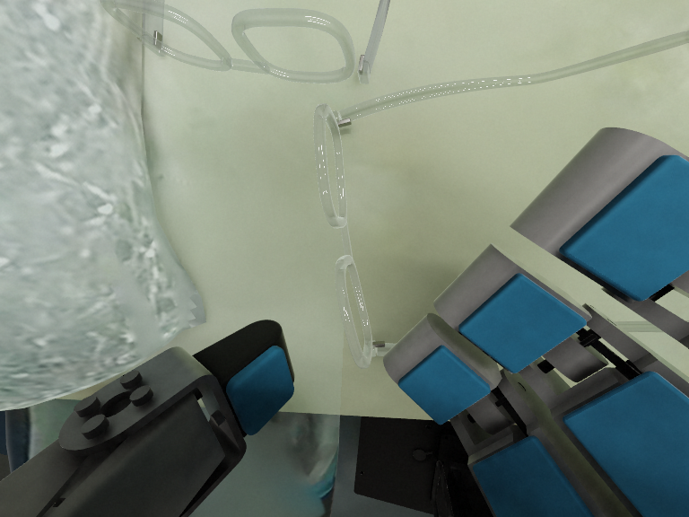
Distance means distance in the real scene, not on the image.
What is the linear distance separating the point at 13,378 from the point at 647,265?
285 mm

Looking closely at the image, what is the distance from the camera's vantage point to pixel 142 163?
0.532 ft

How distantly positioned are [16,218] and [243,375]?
0.143 m

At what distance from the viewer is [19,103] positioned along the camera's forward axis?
11.6 cm

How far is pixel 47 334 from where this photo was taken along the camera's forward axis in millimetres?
144

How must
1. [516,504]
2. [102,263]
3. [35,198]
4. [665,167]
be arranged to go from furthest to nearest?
[102,263], [35,198], [516,504], [665,167]

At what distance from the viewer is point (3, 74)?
0.374 feet

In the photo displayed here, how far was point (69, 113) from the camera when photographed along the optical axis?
0.432 ft

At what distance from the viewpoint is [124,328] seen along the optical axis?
0.158 meters

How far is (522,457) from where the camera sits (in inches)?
2.66

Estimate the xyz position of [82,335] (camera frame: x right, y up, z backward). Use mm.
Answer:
(-157, -46, -150)

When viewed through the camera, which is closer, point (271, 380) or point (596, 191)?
point (596, 191)

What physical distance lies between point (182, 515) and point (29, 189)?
0.503 ft

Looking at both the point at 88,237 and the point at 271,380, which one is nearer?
the point at 271,380

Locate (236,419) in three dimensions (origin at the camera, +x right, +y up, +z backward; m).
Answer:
(-0.031, -0.046, -0.071)

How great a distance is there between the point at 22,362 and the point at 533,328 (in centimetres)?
25.3

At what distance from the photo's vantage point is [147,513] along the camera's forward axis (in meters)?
0.054

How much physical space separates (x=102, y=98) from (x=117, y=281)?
0.354 feet

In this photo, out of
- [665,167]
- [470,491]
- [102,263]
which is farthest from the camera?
[470,491]

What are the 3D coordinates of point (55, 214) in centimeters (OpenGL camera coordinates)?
(-14.2, 2.2, -12.3)

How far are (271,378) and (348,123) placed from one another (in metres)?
0.130

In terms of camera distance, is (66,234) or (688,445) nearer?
(688,445)

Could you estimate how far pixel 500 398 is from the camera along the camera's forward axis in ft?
0.268
